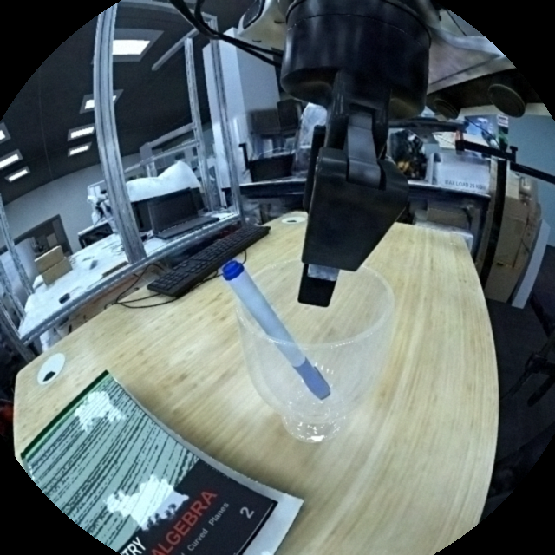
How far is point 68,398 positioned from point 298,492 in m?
0.371

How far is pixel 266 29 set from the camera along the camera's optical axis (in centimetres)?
7.4

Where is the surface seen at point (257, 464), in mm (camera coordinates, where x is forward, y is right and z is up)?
(159, -20, -183)

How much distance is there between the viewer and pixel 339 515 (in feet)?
0.335

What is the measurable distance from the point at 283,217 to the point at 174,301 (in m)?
0.636

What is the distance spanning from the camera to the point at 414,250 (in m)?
0.523

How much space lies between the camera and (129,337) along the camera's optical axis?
0.340 metres

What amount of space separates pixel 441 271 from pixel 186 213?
1200 mm

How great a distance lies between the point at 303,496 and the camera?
0.411 ft

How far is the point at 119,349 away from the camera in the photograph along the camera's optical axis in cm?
31.1

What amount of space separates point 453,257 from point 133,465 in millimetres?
731

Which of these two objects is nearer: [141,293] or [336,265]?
[336,265]

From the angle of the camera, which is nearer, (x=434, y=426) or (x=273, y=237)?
(x=434, y=426)

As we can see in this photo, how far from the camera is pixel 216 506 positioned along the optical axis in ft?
0.284

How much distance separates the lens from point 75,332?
355 millimetres

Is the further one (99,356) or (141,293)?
(141,293)

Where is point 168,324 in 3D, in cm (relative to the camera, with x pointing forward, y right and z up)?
(36.8, -20.3, -8.8)

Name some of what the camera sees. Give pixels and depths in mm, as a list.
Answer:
- white box (462, 173): 693 mm
- blue marker (244, 287): 95 mm
- carton (53, 260): 738 mm
- laptop (161, 209): 1025 mm
- black keyboard (184, 276): 486 mm
